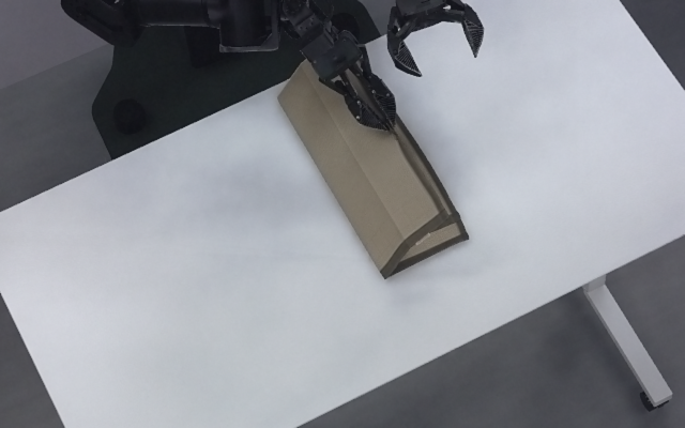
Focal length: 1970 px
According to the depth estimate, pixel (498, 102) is 3.40m from the camera.
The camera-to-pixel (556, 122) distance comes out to 3.37m.
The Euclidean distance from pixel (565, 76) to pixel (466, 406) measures 0.86m.
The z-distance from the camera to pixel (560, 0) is 3.49m.
